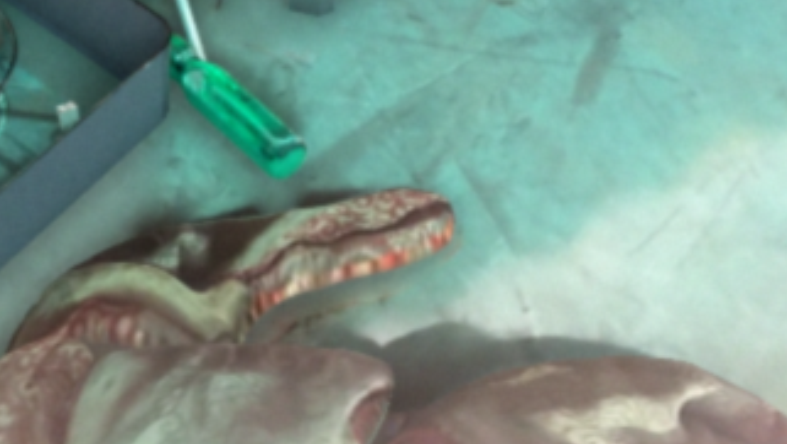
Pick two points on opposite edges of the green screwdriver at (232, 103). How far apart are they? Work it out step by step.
Actual size ≈ 2.2 cm
Edge pixels: (213, 124), (246, 88)
Size in the image = √((246 - 213)² + (124 - 88)²) = 49 px
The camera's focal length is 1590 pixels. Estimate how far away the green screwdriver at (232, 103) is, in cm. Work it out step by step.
Depth = focal length · actual size / size in the image = 1590 · 2.2 / 49 = 71.4 cm
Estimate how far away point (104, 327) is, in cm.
62.7
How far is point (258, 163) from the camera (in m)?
0.711
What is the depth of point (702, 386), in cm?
61.2
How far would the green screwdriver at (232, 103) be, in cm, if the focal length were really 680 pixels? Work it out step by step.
Depth = focal length · actual size / size in the image = 680 · 2.2 / 49 = 30.5 cm
